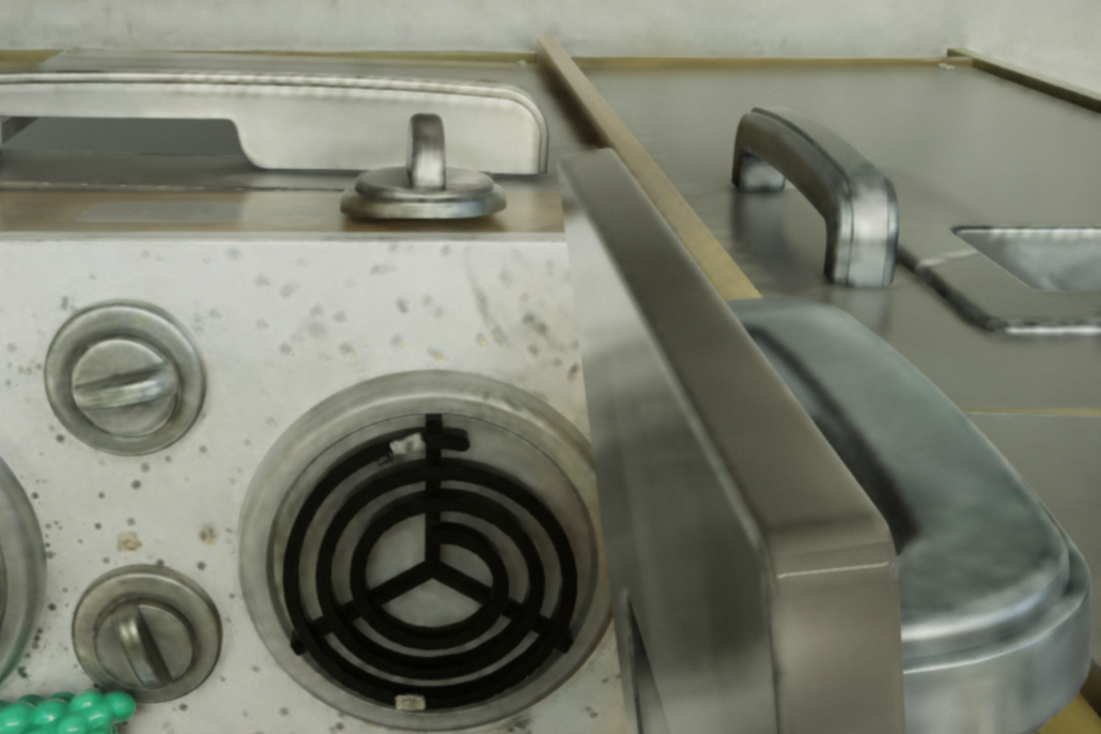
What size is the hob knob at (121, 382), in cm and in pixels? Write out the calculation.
True size ~ 3.6 cm
Edge pixels: (76, 360), (176, 410)
Apparent size = sqrt((176 - 76)**2 + (410 - 360)**2) = 112 px
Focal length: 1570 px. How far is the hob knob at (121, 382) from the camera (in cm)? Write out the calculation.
Distance = focal length * true size / apparent size = 1570 * 3.6 / 112 = 50.5 cm
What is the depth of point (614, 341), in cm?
19.5
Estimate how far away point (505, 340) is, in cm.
52.0
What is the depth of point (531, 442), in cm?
52.0
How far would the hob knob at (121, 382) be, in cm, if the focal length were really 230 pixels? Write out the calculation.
Distance = focal length * true size / apparent size = 230 * 3.6 / 112 = 7.4 cm
